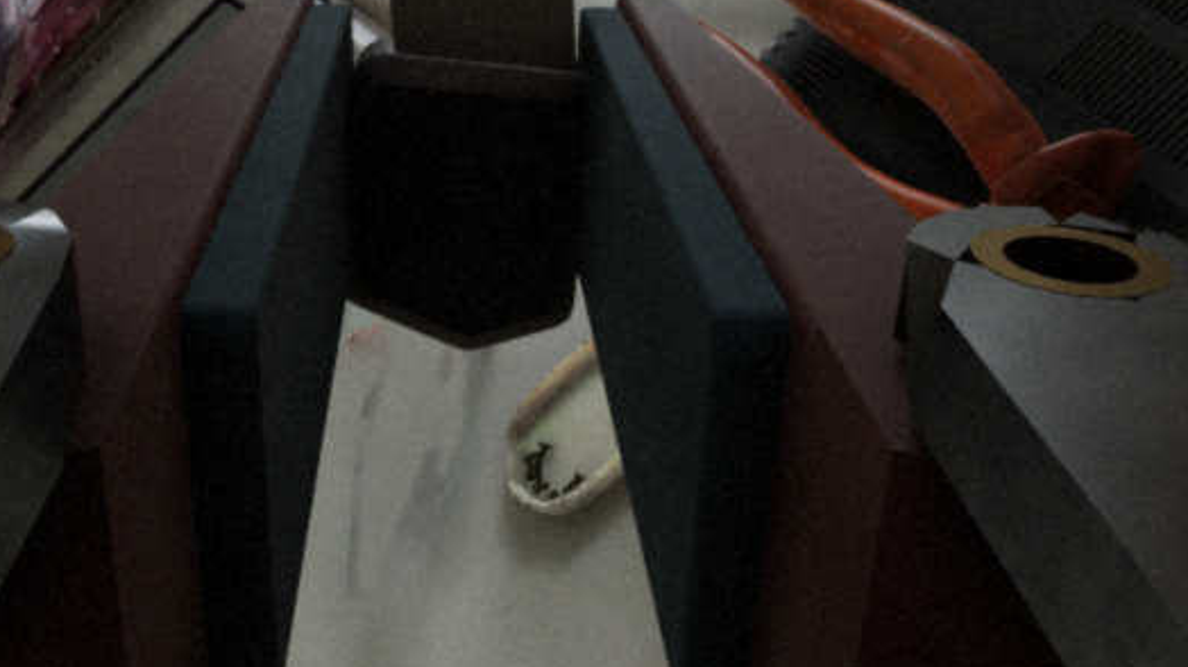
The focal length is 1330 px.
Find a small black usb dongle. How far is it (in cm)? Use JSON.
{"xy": [438, 248], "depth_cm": 10.3}
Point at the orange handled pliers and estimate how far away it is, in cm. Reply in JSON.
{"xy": [1114, 164], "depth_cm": 26.9}
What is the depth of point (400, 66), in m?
0.097
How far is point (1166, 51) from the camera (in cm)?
29.0
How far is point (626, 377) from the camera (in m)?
0.077
